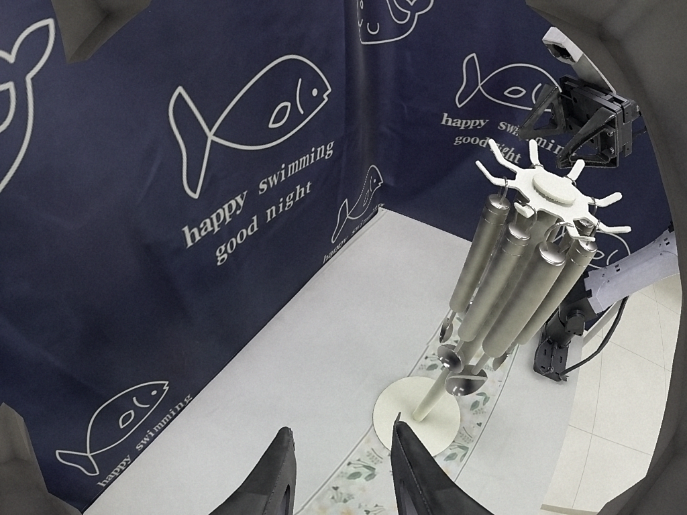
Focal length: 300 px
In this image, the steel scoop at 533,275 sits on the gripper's right.
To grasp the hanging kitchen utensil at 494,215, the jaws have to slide right.
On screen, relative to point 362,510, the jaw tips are higher.
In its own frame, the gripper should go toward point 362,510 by 3 cm to the right and 36 cm down.
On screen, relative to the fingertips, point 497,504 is lower.
